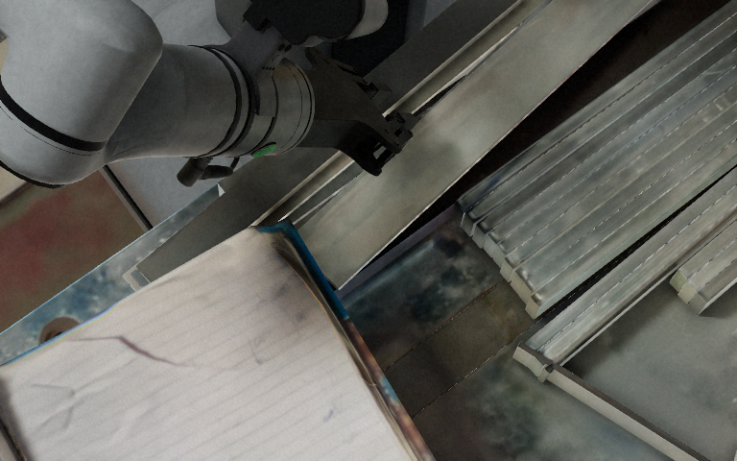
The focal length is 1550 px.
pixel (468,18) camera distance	1.074 m
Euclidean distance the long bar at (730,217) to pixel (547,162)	0.130 m
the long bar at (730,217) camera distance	1.057 m
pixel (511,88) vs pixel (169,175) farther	pixel (169,175)
